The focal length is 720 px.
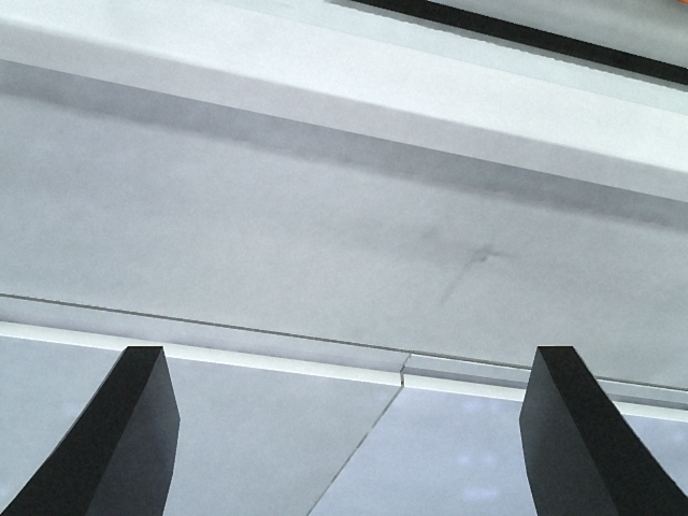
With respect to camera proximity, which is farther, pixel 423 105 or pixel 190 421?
pixel 190 421

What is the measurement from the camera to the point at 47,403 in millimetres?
540

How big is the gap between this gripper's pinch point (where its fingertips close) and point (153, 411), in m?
0.034

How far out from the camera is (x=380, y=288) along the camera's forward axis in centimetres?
45.4

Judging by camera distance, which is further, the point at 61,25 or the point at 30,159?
the point at 30,159

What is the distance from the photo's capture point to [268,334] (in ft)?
1.610

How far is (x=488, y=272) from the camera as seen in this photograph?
0.442 meters

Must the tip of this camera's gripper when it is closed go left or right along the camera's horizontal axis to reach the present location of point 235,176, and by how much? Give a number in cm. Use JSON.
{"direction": "left", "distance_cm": 5.7}

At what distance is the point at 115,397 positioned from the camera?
4.28 inches

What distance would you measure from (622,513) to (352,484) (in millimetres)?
617

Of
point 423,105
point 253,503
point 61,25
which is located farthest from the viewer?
point 253,503

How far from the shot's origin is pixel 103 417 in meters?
0.105

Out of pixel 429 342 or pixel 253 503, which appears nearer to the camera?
pixel 429 342

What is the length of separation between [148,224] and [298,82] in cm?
13.5

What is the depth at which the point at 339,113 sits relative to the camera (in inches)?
13.01

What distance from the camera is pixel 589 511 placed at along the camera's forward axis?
0.100 meters

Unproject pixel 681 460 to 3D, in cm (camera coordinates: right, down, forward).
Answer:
(30.4, 18.3, 64.9)

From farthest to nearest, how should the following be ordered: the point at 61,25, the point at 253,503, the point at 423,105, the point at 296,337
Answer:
the point at 253,503 → the point at 296,337 → the point at 423,105 → the point at 61,25

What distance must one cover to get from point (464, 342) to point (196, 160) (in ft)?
0.788

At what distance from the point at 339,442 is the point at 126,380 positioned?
51.1 centimetres

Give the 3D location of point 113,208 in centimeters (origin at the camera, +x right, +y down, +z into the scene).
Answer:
(-12.5, -2.7, 39.1)

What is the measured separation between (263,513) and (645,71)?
0.558m

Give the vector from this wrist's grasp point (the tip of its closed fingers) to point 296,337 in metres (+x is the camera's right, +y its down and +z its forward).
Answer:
(-0.034, 0.032, 0.366)

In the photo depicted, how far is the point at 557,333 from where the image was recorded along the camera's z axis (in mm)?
499

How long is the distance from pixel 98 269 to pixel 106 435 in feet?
1.153

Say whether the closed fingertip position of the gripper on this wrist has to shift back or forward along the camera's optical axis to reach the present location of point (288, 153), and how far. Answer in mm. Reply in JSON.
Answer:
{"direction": "forward", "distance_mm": 233}

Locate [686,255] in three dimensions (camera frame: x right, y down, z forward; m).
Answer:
(0.206, -0.002, 0.432)
